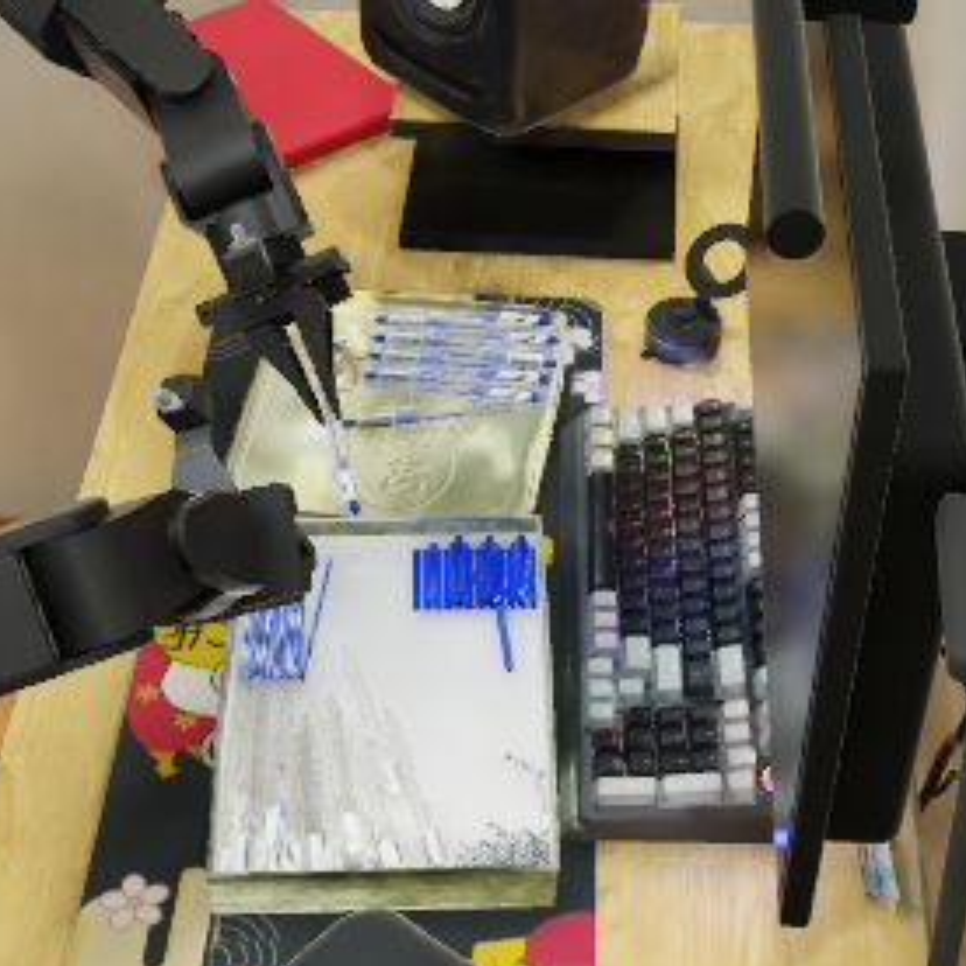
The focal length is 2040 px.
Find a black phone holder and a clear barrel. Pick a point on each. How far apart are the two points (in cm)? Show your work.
Black phone holder: pixel (666, 334), depth: about 152.7 cm
Clear barrel: pixel (313, 848), depth: about 117.9 cm
Gap in the image plane: about 42.2 cm
Depth gap = 152.7 - 117.9 = 34.8 cm
Distance = sqrt(gap in the image plane^2 + depth gap^2) = sqrt(42.2^2 + 34.8^2) = 54.7 cm
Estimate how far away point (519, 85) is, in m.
1.49
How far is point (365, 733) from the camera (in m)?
1.27
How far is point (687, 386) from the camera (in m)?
1.52
